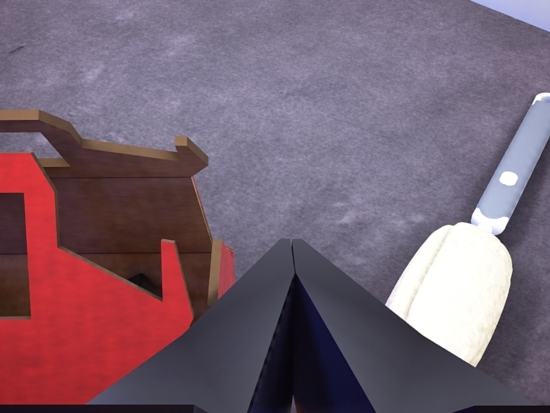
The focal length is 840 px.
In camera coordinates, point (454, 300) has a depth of 38.8 cm.
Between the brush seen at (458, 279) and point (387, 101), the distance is 23.0 cm.
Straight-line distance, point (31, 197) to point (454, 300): 24.6 cm.
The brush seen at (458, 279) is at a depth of 39.9 cm.
